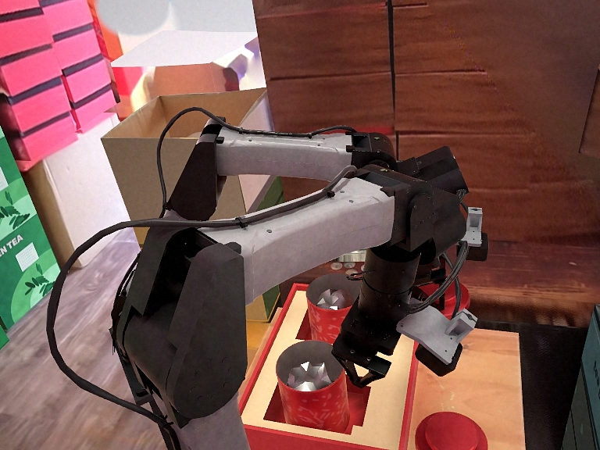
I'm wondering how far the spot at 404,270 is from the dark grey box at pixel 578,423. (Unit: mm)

639 mm

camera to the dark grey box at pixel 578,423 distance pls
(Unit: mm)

941 mm

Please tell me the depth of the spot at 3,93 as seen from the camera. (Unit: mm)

1608 mm

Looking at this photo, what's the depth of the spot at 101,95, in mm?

2059 mm

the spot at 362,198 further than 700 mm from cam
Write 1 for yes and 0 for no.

0

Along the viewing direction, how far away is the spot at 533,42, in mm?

880 mm

